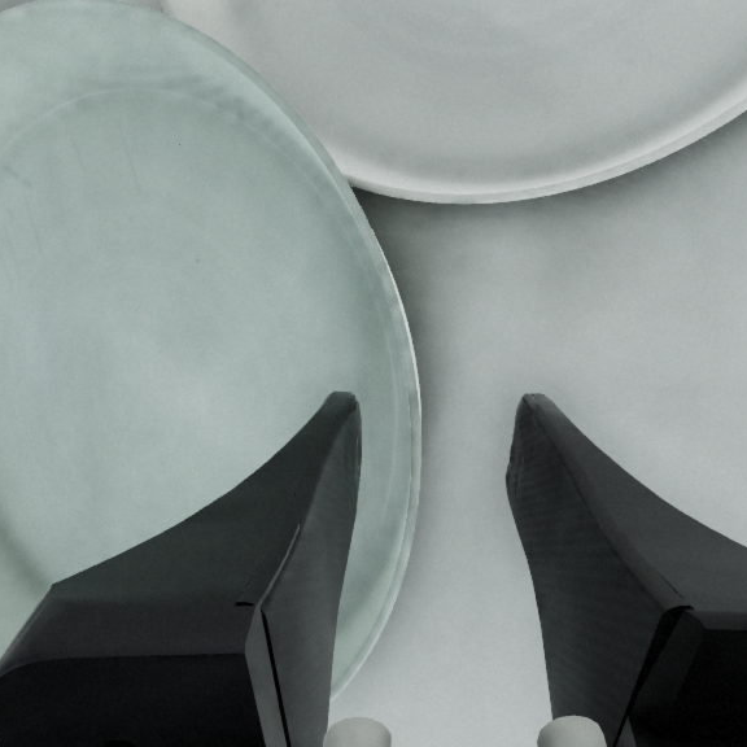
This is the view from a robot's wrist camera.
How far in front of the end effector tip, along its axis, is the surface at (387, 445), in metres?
0.012 m
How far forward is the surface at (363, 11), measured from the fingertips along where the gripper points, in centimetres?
8.1 cm
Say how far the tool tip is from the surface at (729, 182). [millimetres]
89 mm
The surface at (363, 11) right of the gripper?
no
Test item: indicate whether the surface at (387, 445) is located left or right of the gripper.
left
